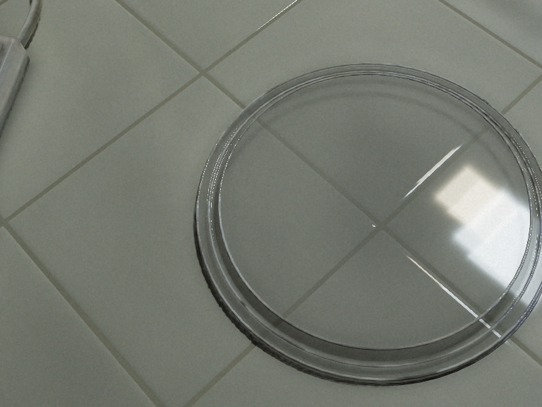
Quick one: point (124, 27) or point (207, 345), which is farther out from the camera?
point (124, 27)

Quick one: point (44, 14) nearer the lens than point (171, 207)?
no

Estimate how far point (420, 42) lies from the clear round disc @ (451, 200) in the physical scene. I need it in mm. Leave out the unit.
123

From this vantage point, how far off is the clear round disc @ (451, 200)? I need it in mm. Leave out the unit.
364

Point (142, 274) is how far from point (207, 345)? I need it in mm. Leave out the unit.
56

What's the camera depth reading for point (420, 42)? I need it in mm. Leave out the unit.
432

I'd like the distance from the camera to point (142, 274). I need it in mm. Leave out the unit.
372

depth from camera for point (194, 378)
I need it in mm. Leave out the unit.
343

